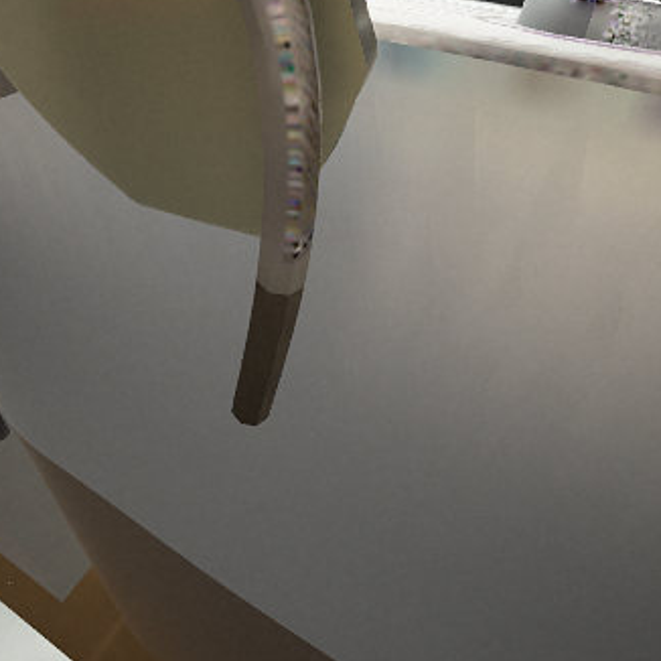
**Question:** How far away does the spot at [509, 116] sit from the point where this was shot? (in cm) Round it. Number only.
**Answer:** 15

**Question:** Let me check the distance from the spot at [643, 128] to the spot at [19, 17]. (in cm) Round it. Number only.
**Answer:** 17

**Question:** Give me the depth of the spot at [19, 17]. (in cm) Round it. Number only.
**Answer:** 18

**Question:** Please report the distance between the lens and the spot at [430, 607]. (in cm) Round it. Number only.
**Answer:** 34

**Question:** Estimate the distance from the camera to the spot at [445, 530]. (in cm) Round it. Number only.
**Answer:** 29

